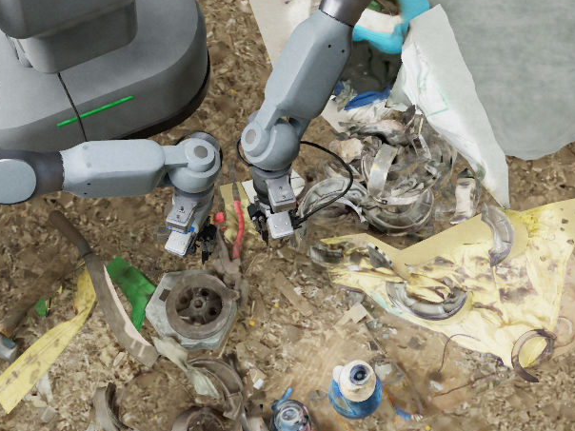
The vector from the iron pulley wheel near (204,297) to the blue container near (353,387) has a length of 0.36 m.
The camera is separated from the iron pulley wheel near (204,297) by 3.10 m.
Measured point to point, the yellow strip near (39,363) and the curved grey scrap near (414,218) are 0.79 m apart.
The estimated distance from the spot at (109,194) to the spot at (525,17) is 1.01 m.
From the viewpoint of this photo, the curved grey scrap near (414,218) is 3.17 m away.
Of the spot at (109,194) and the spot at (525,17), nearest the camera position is the spot at (109,194).
